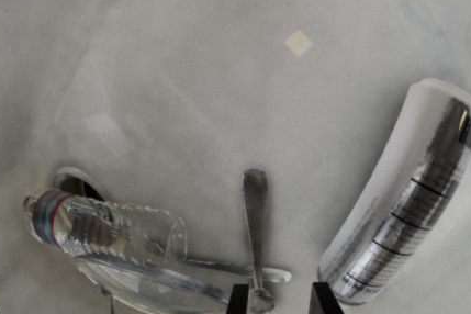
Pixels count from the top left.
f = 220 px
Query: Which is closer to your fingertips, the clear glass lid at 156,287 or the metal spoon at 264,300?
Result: clear glass lid
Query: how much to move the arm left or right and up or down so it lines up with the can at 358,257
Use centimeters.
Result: right: 5.0; up: 0.4
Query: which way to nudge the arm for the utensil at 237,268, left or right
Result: left
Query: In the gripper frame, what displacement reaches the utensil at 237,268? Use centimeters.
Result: left: 3.2; down: 3.5; forward: 9.3
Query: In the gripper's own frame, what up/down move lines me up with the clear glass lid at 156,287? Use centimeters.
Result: down: 2.3
